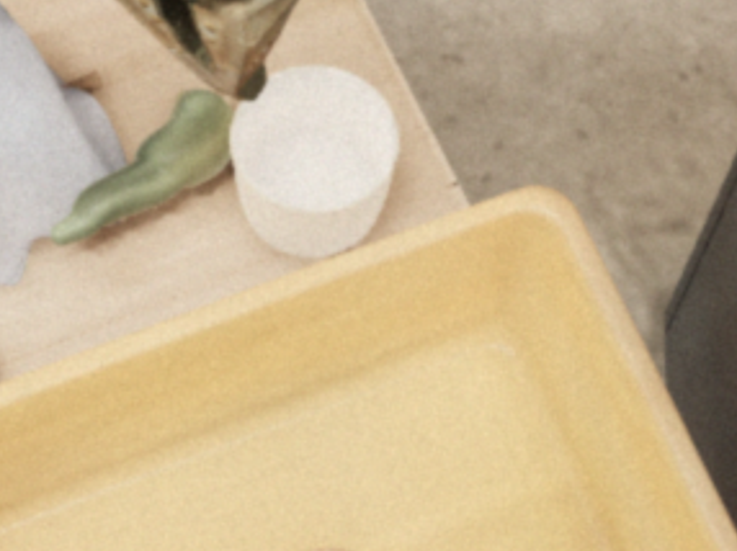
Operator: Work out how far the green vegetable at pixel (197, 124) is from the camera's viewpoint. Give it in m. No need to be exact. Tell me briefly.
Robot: Approximately 1.2 m.
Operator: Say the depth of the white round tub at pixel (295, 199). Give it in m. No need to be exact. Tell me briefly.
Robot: Maybe 1.2 m.
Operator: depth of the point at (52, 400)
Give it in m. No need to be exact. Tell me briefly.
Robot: It's roughly 1.1 m from the lens.
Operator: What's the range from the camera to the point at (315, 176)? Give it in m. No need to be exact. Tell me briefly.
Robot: The depth is 1.2 m.
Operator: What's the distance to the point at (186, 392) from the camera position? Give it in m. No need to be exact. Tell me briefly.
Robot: Roughly 1.1 m from the viewpoint.
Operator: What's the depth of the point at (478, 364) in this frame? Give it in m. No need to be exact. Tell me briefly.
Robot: Its depth is about 1.2 m.
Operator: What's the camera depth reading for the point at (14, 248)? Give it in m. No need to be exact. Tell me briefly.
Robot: Around 1.2 m.
